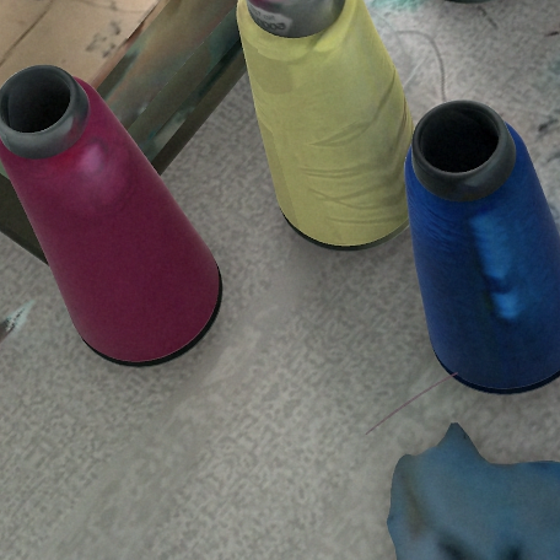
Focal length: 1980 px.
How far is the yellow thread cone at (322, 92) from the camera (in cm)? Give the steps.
True size: about 6.1 cm
Edges: (255, 109), (397, 74)
Size in the image = sqrt((397 - 255)^2 + (109 - 74)^2) = 146 px
Distance = focal length * true size / size in the image = 1980 * 6.1 / 146 = 82.7 cm
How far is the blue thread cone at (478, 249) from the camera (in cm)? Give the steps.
True size: about 5.7 cm
Edges: (416, 270), (554, 224)
Size in the image = sqrt((554 - 416)^2 + (270 - 224)^2) = 145 px
Distance = focal length * true size / size in the image = 1980 * 5.7 / 145 = 77.8 cm
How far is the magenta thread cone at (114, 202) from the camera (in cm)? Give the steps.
True size: about 5.8 cm
Edges: (43, 251), (158, 174)
Size in the image = sqrt((158 - 43)^2 + (251 - 174)^2) = 138 px
Distance = focal length * true size / size in the image = 1980 * 5.8 / 138 = 83.2 cm
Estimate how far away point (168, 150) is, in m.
0.933
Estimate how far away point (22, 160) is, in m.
0.771
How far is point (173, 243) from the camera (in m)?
0.843
